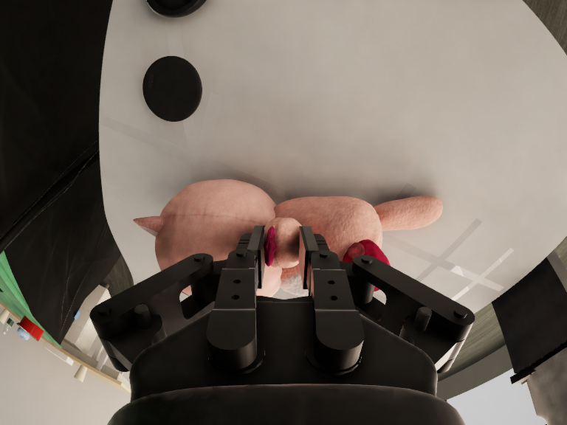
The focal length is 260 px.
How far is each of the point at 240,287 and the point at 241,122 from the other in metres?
0.154

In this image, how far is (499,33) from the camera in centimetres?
11.7

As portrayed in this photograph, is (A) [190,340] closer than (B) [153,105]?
Yes

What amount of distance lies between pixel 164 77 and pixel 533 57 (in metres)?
0.312

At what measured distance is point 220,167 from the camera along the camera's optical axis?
0.227 meters

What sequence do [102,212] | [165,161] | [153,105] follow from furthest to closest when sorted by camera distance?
[102,212] → [165,161] → [153,105]

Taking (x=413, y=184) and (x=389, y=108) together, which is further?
(x=413, y=184)

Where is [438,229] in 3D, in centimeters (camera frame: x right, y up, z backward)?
(16.0, -1.8, -23.8)

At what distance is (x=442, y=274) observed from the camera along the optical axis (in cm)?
27.7

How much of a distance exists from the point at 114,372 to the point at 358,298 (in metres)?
2.032

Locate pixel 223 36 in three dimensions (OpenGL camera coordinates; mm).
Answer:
(-44, 129, -158)

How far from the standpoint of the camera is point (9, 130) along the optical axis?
10.75 inches

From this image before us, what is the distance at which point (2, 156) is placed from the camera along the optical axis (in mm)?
276

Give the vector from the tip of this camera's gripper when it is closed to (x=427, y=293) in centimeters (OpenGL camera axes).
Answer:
(5.3, -1.0, 7.0)

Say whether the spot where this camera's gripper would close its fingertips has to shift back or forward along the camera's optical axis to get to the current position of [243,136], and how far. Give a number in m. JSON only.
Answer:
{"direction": "forward", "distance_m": 0.054}

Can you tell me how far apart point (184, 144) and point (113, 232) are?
19.5 cm

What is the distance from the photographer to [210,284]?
0.349ft

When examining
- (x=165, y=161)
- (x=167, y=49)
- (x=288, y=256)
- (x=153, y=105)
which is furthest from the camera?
(x=165, y=161)

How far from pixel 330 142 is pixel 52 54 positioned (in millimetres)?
545

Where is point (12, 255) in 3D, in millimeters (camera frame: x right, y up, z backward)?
(-639, -102, -373)

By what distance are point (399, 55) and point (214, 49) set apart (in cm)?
13.5

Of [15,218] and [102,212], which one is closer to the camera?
[15,218]

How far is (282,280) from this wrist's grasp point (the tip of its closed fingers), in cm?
5.2

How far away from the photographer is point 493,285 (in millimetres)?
282

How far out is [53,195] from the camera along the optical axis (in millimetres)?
429

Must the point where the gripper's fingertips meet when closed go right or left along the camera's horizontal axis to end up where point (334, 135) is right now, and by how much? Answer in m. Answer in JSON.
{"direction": "right", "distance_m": 0.041}

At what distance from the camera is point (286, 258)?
0.469 feet
